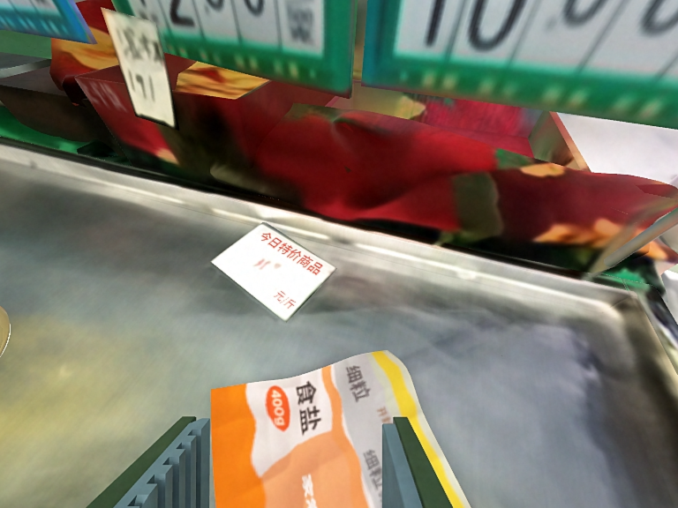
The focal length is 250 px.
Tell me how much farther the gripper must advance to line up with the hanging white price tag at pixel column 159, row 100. 19.1 cm.
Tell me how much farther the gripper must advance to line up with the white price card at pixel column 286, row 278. 25.3 cm.
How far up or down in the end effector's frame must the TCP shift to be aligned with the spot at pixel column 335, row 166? 17.2 cm up.
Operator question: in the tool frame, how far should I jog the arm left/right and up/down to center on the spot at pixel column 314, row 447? 0.8 cm left; 9.4 cm down.
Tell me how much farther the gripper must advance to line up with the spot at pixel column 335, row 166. 27.5 cm.
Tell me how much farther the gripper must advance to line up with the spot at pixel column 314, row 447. 13.4 cm.
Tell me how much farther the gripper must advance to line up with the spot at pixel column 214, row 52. 15.0 cm.
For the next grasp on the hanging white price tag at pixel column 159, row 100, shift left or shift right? Left.
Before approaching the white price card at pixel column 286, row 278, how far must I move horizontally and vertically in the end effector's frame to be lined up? 5.4 cm left; 2.5 cm up.
